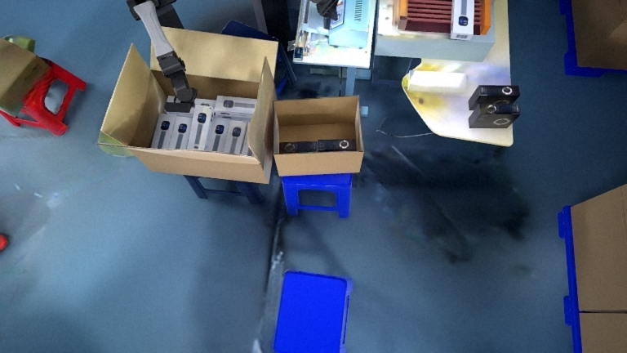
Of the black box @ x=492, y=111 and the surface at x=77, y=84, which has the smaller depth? Pretty sure it's the black box @ x=492, y=111.
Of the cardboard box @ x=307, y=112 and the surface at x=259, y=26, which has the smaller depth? Pretty sure it's the cardboard box @ x=307, y=112.
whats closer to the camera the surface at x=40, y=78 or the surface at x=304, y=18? I'd say the surface at x=304, y=18.
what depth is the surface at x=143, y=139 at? Approximately 1.73 m.
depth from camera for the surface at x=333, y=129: About 1.81 m from the camera.
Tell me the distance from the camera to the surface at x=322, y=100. 1.61 m from the camera.
